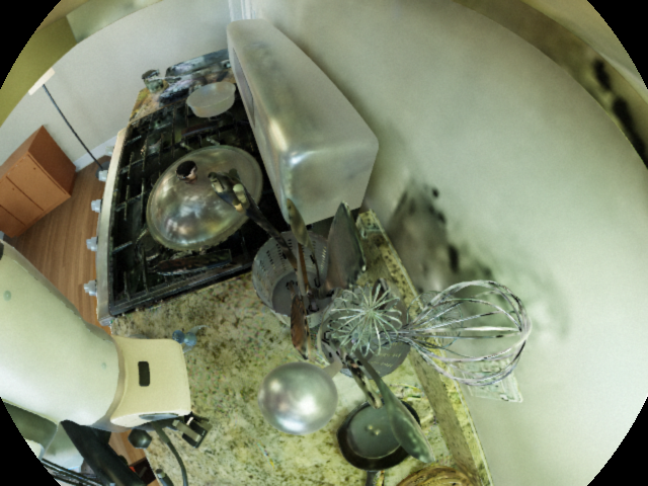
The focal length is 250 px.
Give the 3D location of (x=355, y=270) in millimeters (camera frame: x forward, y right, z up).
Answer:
(216, 28, -25)

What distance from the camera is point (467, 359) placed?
143 mm

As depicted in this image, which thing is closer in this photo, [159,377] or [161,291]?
[159,377]

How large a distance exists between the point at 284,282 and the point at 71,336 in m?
0.416

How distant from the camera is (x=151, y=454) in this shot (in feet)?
0.985

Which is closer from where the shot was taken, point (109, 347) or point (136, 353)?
point (109, 347)

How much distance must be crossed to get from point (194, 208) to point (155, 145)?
1.675 ft

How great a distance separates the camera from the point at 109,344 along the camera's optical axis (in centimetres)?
12.5

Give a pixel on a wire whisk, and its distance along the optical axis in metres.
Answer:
(523, 331), 0.135 metres

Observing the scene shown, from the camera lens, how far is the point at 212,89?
2.281 feet

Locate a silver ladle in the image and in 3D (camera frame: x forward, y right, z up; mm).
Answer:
(307,395), at (203, -16, -144)

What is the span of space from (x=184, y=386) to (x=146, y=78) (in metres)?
1.252

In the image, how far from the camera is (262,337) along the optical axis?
445 mm

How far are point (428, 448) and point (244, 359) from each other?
1.216 ft

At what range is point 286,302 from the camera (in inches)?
18.74

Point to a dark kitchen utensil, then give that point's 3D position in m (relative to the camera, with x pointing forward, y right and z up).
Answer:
(234, 196), at (0.282, -0.108, 0.056)

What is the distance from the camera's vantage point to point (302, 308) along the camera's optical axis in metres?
0.266

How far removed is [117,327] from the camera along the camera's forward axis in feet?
1.367

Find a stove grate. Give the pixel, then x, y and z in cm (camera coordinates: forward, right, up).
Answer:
(122, 170), at (57.6, -64.1, 23.0)

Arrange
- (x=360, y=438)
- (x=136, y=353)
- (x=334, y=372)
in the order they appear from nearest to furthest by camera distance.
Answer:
1. (x=136, y=353)
2. (x=334, y=372)
3. (x=360, y=438)

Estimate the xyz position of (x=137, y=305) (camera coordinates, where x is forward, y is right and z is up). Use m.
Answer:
(0.430, -0.418, -0.139)
